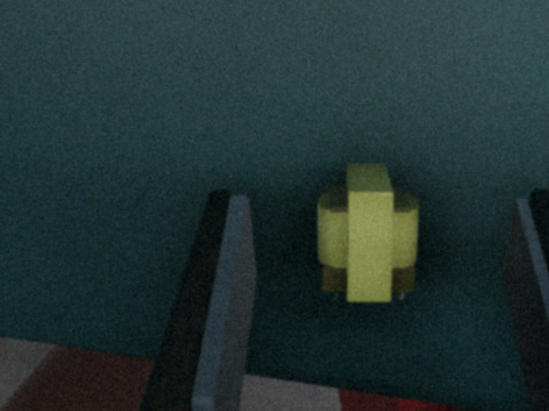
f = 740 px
distance from camera to the loose component at pixel (x=356, y=244)? No need to be exact. Reply in plain English. Estimated at 5 inches.
With the gripper opened to 1.3 inches, will the loose component at pixel (x=356, y=244) fit between the fingers? Yep.
